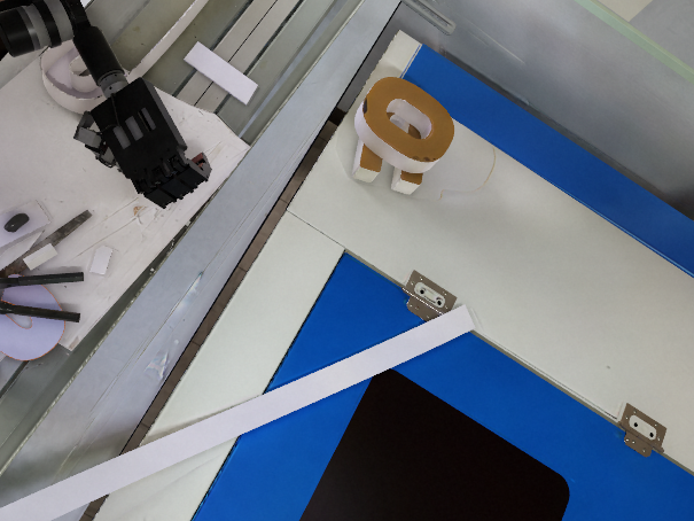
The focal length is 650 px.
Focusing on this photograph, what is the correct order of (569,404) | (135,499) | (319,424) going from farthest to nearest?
(569,404)
(319,424)
(135,499)

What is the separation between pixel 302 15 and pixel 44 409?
3.074 ft

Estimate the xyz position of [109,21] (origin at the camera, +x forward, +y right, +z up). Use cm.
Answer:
(129.7, -47.8, 48.2)

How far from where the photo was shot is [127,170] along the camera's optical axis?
1048 mm

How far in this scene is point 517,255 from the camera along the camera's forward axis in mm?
1462

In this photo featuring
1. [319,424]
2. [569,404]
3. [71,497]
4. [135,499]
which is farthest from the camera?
[569,404]

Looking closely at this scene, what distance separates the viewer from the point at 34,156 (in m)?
1.150

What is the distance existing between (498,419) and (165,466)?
2.197 ft

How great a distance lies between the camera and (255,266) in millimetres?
1270

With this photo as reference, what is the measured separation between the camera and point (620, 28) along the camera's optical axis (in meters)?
1.616

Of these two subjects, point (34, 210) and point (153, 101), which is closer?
point (153, 101)

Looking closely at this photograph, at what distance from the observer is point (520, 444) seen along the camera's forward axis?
134.4cm

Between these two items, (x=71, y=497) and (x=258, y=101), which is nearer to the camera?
(x=71, y=497)

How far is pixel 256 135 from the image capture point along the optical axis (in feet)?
4.223

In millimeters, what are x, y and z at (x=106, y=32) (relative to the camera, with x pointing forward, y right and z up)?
(1293, -484, 457)

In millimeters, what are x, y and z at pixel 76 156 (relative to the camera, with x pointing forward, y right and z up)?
(1171, -495, 190)

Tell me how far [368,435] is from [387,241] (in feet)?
1.309

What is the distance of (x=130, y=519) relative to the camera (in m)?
1.088

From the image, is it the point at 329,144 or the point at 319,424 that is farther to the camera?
the point at 329,144

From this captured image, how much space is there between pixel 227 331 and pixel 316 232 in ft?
0.896

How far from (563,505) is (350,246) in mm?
687

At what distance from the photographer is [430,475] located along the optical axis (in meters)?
1.268

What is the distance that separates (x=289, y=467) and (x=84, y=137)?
683 millimetres
